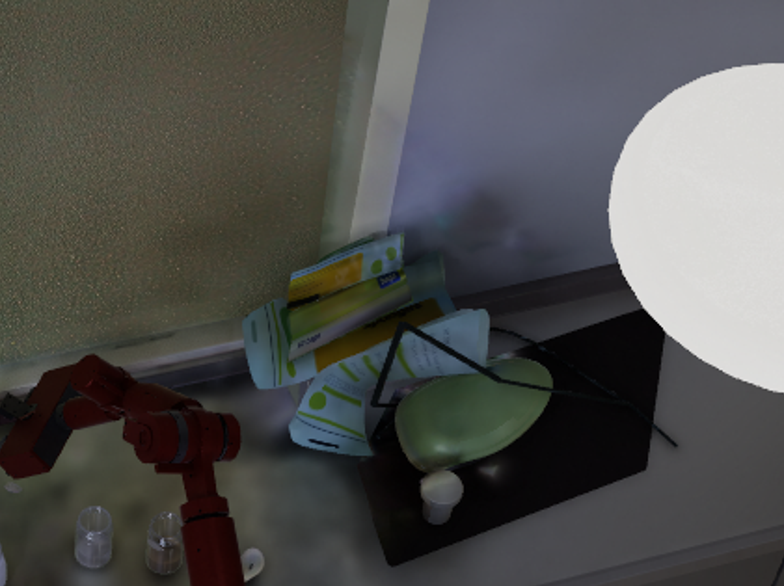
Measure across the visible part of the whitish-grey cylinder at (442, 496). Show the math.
Real span ≈ 8.4 cm
Endpoints: (442, 468), (442, 524)
Apparent span = 524 - 468 = 56 px
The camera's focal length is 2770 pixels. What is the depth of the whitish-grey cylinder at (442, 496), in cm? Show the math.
Distance = focal length × real span / apparent span = 2770 × 8.4 / 56 = 415.5 cm
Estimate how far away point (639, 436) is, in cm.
412.2
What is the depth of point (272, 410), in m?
4.056
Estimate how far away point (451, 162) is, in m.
3.892
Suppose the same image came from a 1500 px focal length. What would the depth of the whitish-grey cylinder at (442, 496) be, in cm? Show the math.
Distance = focal length × real span / apparent span = 1500 × 8.4 / 56 = 225.0 cm
